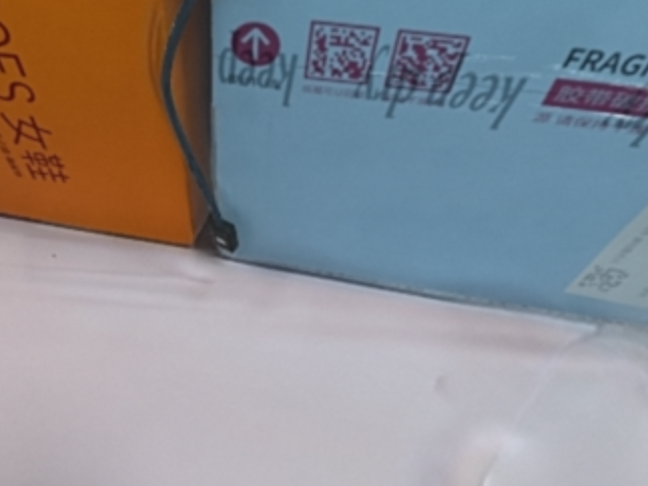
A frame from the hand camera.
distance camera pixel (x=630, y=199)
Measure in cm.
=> roughly 25.8 centimeters
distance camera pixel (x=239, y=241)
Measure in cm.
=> roughly 31.1 centimeters
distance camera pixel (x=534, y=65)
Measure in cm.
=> roughly 20.8 centimeters
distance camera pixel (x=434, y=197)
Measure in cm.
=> roughly 26.9 centimeters
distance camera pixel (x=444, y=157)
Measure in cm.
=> roughly 24.7 centimeters
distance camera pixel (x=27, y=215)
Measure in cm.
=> roughly 31.7 centimeters
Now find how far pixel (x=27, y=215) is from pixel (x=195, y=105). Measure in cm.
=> roughly 14.2 centimeters
